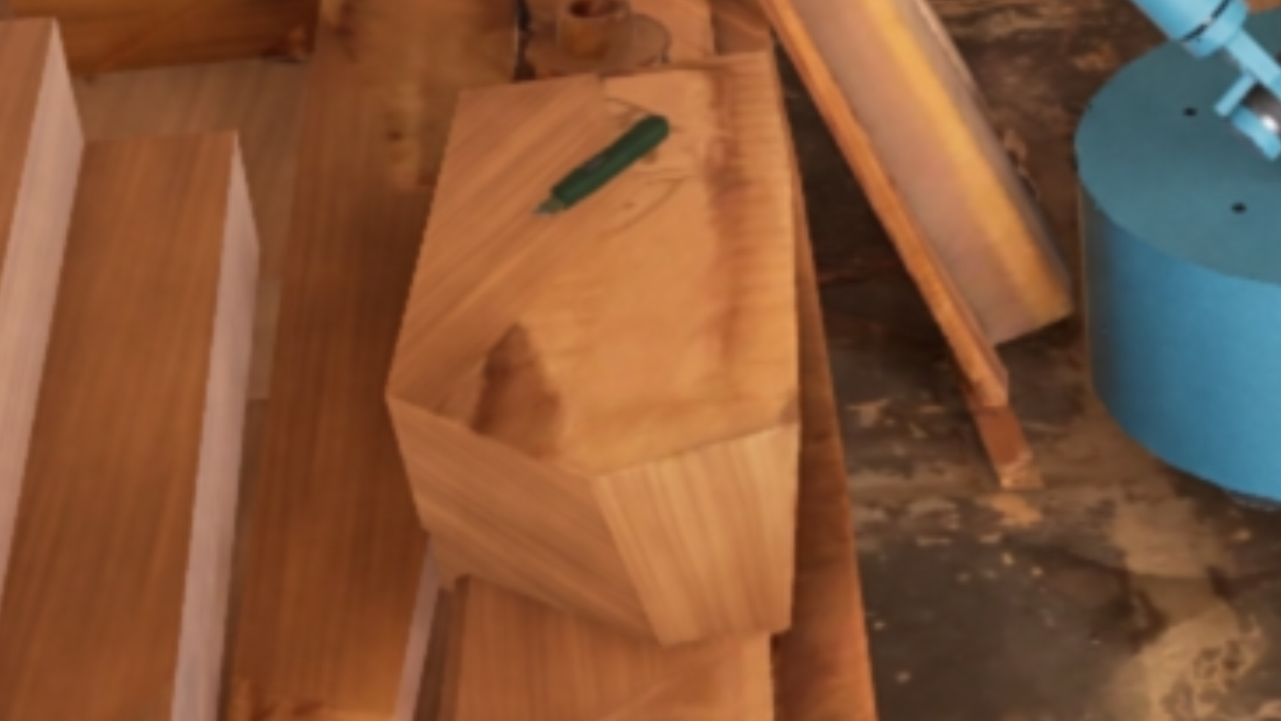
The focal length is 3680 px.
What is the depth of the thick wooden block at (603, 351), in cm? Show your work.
True size ~ 27.5 cm
Edge pixels: (392, 359), (797, 345)
Size in pixels = sqrt((797 - 392)**2 + (359 - 345)**2) = 405 px
Distance = focal length * true size / size in pixels = 3680 * 27.5 / 405 = 249.9 cm
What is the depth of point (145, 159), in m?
2.868
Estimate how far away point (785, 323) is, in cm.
251.5
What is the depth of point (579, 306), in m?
2.537
